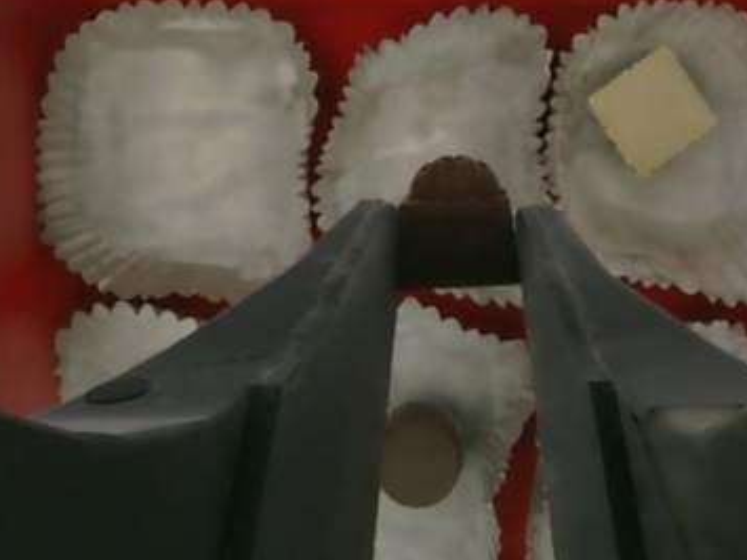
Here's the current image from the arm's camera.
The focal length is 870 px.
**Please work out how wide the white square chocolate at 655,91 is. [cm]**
I'd say 2.8 cm.

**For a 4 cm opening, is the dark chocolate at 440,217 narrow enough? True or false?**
true

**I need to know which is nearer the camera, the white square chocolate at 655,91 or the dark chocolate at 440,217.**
The dark chocolate is closer.

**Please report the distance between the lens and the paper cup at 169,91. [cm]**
I'd estimate 24.5 cm.

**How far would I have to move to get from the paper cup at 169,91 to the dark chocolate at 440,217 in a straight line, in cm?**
Somewhere around 13.5 cm.

